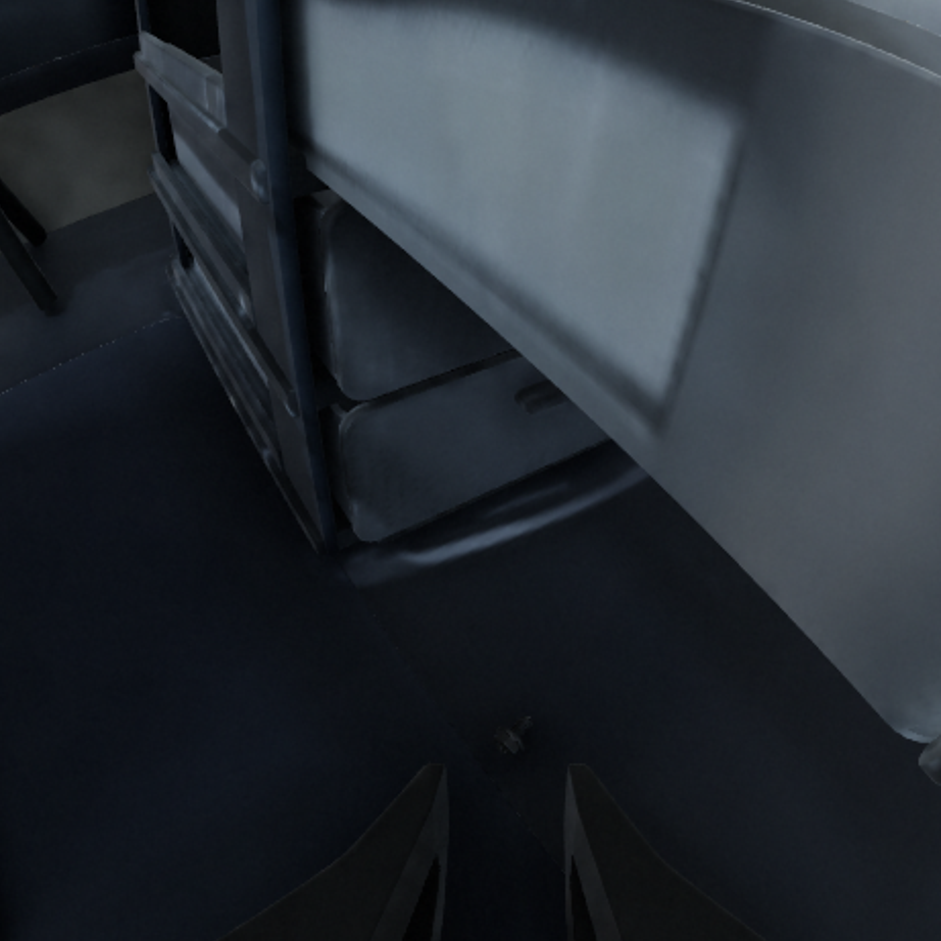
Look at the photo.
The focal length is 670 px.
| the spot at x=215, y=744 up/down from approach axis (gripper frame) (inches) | down by 0.7 |
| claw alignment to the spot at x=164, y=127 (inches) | left by 5.4, then up by 5.7 |
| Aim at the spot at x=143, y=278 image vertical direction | up |
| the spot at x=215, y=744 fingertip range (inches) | 2.8 |
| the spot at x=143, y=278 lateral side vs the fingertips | left |
